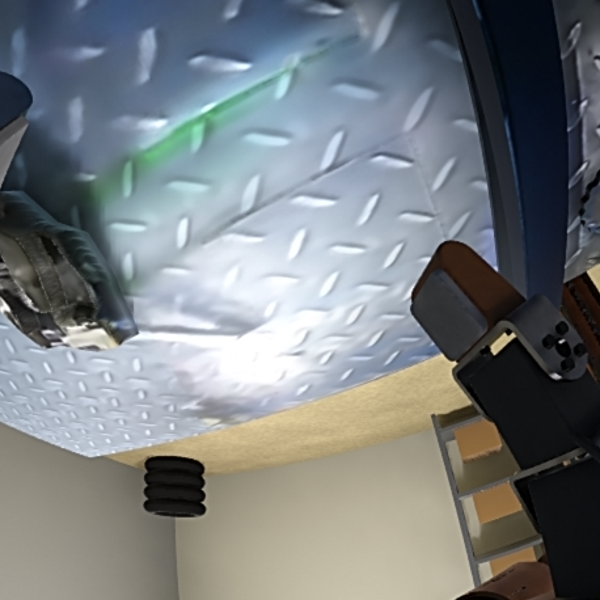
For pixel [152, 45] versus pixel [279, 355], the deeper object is pixel [279, 355].
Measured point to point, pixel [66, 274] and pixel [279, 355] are 18.3 centimeters apart.
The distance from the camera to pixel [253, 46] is 12.4 centimeters.
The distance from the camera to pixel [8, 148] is 6.1 centimeters.
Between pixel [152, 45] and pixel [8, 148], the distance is 8.7 centimeters.
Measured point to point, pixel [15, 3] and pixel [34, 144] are 6.8 centimeters apart.
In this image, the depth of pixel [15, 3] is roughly 9.0 centimeters.
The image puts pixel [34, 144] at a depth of 14.3 centimeters.
